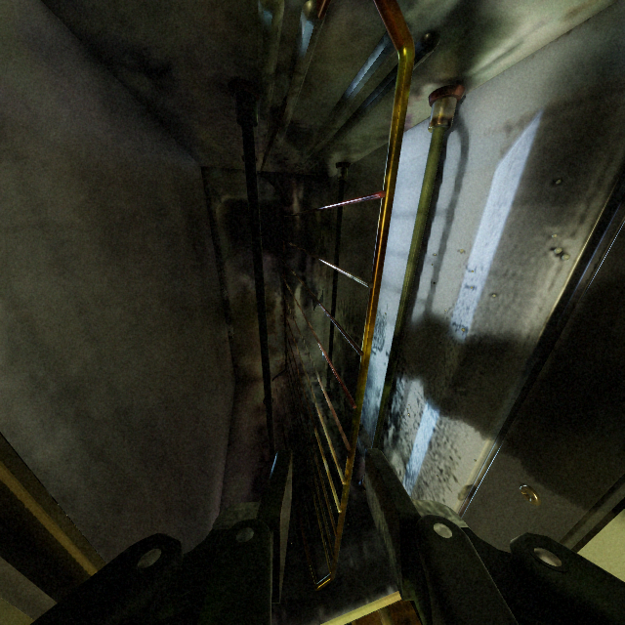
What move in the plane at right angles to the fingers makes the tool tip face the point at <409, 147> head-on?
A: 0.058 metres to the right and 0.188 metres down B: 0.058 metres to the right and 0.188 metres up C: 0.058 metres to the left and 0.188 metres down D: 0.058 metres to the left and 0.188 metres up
B: 0.058 metres to the right and 0.188 metres up

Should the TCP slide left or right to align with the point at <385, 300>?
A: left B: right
B: right

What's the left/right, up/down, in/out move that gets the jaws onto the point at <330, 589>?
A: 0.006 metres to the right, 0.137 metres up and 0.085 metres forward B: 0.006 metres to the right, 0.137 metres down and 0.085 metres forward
B: 0.006 metres to the right, 0.137 metres down and 0.085 metres forward

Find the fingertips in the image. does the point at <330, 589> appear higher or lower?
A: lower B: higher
A: lower

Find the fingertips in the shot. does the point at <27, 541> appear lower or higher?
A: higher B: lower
B: lower

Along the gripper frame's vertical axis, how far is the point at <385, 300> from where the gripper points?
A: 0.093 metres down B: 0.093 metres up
B: 0.093 metres up

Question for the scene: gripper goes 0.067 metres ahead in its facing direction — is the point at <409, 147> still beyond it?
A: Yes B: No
B: No

